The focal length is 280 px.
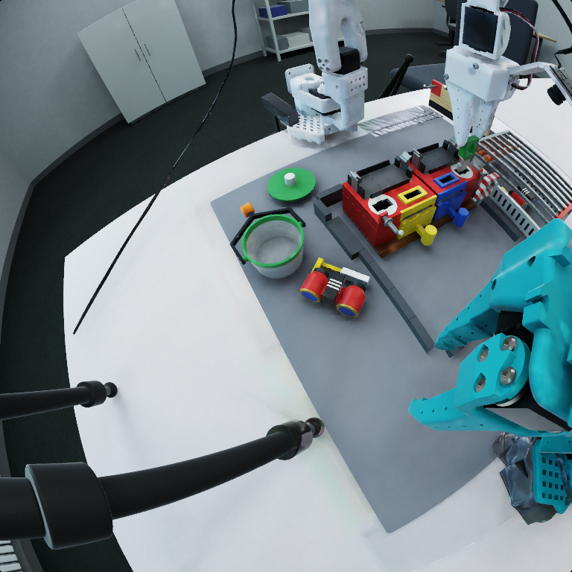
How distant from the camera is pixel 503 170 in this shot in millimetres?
288

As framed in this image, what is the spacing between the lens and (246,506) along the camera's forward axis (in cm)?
17.8

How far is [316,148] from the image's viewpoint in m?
0.352

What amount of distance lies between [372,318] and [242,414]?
0.456ft

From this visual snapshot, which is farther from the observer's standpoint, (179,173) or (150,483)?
(179,173)

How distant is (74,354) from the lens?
0.884ft

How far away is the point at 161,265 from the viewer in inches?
11.94

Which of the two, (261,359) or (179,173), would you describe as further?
(179,173)

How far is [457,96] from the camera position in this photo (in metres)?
0.158

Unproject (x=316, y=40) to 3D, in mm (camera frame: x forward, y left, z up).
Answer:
(207, -32, 253)

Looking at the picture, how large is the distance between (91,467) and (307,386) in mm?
256

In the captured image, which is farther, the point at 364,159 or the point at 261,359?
the point at 364,159

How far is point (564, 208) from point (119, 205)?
2.025 metres

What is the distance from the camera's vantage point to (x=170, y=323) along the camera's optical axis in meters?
0.266

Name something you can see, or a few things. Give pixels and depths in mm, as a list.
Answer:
- lid (287, 188): 308 mm
- yellow drawer (418, 220): 243 mm
- slatted metal rack (547, 198): 195 mm
- pail (274, 240): 282 mm
- long red box (425, 173): 245 mm
- green block (470, 148): 220 mm

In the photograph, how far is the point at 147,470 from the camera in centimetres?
7.4

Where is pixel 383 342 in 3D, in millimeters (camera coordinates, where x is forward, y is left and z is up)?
(223, -83, -48)

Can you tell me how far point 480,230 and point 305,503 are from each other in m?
0.319
